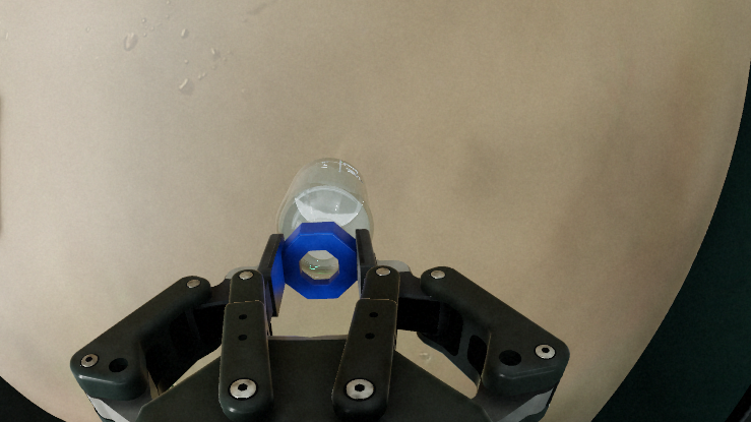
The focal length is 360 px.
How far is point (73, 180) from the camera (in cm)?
30.2
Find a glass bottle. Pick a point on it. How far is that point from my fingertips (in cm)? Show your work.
Where the fingertips would meet: at (320, 250), depth ≈ 16.9 cm
Glass bottle: at (331, 220), depth ≈ 17.7 cm
Forward = object depth - fingertip depth = 17.7 - 16.9 = 0.8 cm
Right of the fingertips ≈ 0.5 cm
Down from the fingertips ≈ -1.4 cm
Distance = √(forward² + right² + down²) = √(0.8² + 0.5² + (-1.4)²) = 1.7 cm
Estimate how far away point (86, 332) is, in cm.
35.7
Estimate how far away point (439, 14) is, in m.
0.277
